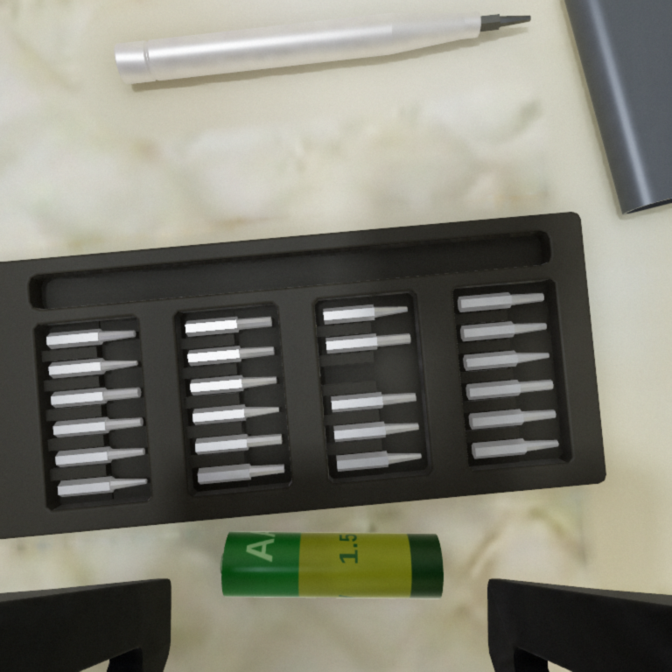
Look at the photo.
The silver screwdriver at (201, 49) lies at roughly 12 centimeters from the camera.
The surface at (225, 9) has a depth from the camera of 13 centimeters.
In this image, the depth of the surface at (398, 137) is roughly 13 centimeters.
Measured in 3D, the distance from the surface at (538, 533) to the silver screwdriver at (201, 49) is 14 centimeters.
The surface at (195, 612) lies at roughly 12 centimeters from the camera.
The range from the camera to the surface at (449, 60) is 13 centimeters.
The surface at (477, 553) lies at roughly 13 centimeters from the camera.
